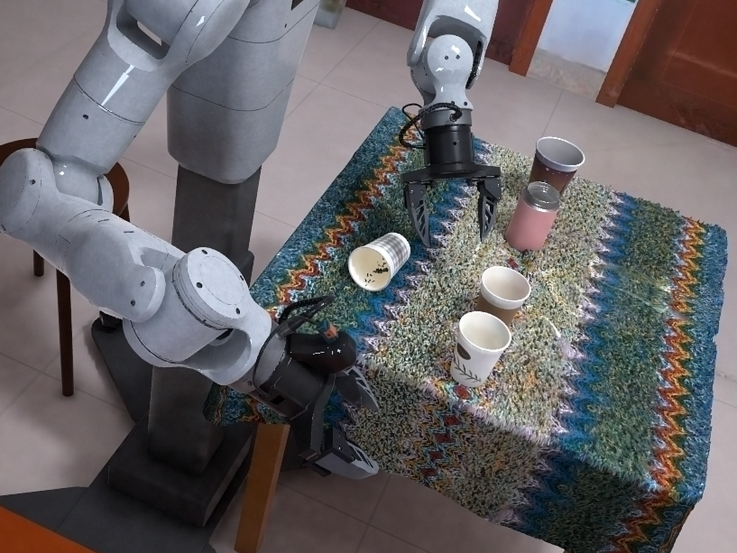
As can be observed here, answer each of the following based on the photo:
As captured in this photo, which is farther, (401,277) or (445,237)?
(445,237)

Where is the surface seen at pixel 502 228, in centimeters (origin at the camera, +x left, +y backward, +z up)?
(-23.3, -156.9, 8.4)

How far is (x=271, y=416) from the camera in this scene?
139.2 cm

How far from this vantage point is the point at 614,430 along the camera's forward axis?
126.2 centimetres

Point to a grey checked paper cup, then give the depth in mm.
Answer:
(370, 256), 1415 mm

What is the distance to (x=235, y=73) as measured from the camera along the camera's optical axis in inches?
44.07

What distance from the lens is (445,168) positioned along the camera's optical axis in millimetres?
1293

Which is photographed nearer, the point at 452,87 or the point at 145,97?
the point at 145,97

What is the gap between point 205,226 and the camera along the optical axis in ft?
4.436

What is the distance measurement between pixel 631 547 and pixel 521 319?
36.1cm

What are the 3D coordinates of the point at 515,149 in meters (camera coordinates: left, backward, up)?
(-0.515, -3.132, 0.445)

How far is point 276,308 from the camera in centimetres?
130.5

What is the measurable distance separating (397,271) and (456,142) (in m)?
0.242

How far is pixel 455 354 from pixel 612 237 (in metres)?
0.515

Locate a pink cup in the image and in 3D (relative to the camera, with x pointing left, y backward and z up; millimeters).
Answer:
(530, 211), at (-267, -1477, 107)

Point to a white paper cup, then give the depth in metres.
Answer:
[482, 355], 1.216 metres

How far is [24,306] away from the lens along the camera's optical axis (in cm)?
213.3

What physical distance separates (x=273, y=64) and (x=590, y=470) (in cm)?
68.6

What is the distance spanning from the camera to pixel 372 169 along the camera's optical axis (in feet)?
5.312

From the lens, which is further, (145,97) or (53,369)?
(53,369)
